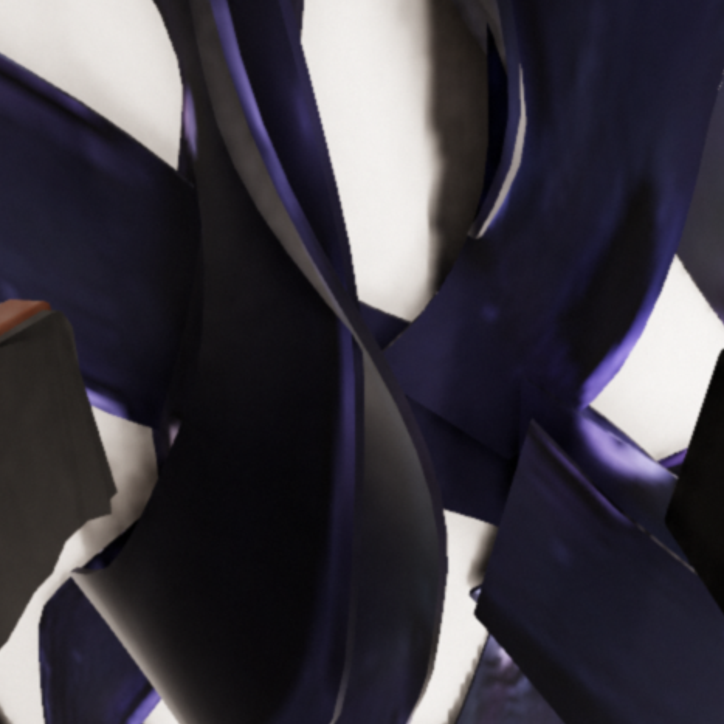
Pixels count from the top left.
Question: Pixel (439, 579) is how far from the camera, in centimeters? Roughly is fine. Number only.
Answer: 8

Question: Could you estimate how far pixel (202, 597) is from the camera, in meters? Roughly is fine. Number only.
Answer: 0.09

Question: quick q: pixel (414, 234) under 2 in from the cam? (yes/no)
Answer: No.

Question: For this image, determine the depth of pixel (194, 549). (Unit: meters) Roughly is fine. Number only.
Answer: 0.09

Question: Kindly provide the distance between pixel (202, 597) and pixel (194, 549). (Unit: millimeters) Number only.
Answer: 8

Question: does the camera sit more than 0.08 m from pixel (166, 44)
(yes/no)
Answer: Yes.

